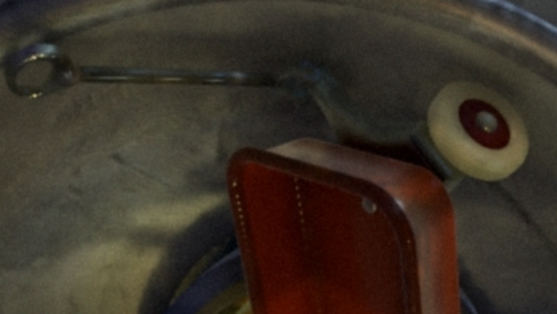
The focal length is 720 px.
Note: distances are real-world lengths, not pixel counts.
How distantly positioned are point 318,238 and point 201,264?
0.052 m

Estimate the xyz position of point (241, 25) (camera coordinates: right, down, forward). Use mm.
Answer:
(-6, -25, 143)

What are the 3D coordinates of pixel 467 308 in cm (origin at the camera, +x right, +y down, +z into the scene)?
(4.6, 3.7, 16.9)

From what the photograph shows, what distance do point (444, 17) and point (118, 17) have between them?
0.053 m

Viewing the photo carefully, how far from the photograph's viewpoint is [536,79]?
0.406ft

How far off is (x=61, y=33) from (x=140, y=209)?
7.5 cm

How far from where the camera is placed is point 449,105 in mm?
132

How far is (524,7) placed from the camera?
18.9 cm

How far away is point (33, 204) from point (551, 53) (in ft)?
0.396

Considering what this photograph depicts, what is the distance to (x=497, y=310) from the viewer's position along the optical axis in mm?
191

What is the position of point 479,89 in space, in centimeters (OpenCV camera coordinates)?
(3.9, -1.3, 13.7)

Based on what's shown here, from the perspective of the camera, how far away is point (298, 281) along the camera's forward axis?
0.543 feet

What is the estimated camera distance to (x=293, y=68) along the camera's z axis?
0.151 m

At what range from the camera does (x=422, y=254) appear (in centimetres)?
12.0

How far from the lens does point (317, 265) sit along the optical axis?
0.166 meters

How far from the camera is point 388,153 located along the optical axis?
0.142 m
